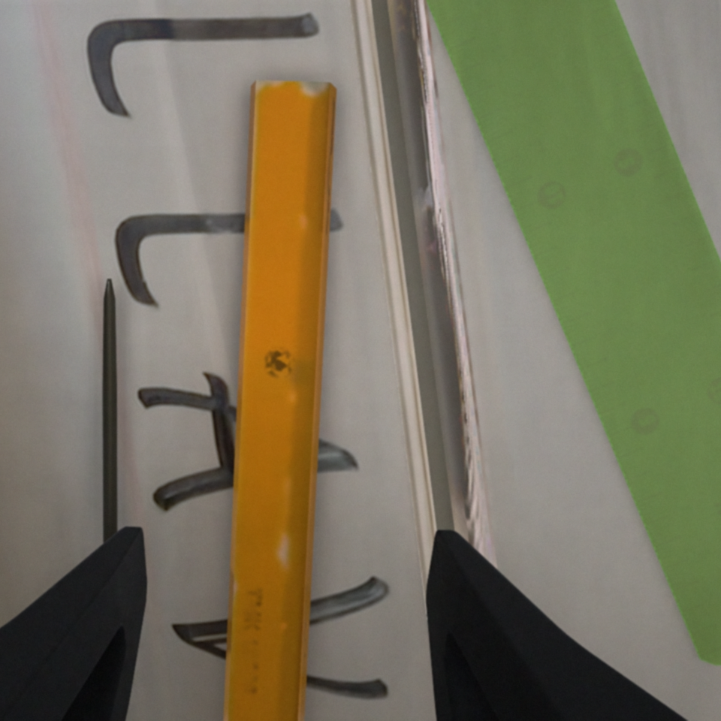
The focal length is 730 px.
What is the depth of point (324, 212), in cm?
14.3
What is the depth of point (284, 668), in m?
0.149
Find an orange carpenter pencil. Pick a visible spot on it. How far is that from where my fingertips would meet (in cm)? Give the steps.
Where the fingertips would meet: pixel (285, 560), depth ≈ 11.5 cm
Orange carpenter pencil: pixel (273, 650), depth ≈ 14.9 cm
Ahead = object depth − fingertip depth = 14.9 − 11.5 = 3.4 cm
Right of the fingertips ≈ -0.2 cm
Down from the fingertips ≈ 2.8 cm
Straight-line distance = √(ahead² + right² + down²) = √(3.4² + (-0.2)² + 2.8²) = 4.4 cm
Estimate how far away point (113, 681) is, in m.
0.101
